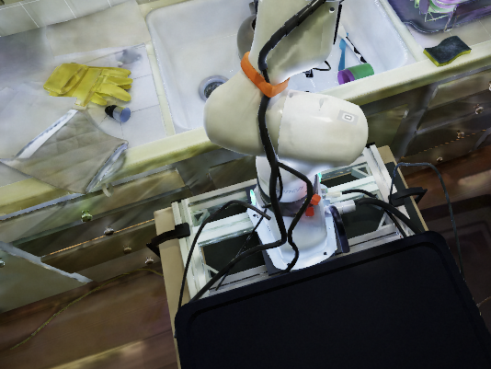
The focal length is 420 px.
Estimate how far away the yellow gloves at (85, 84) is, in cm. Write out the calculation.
True span ≈ 21.2 cm
Endpoints: (47, 80), (123, 89)
Span in pixels = √((123 - 47)² + (89 - 80)²) = 77 px
Depth = focal length × true span / span in pixels = 420 × 21.2 / 77 = 115.6 cm
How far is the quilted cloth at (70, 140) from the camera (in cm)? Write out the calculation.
True span ≈ 20.0 cm
Endpoints: (45, 183), (85, 116)
Span in pixels = √((85 - 45)² + (183 - 116)²) = 78 px
Depth = focal length × true span / span in pixels = 420 × 20.0 / 78 = 107.7 cm
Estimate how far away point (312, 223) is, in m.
0.836
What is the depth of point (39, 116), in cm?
109.7
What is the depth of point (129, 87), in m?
1.162
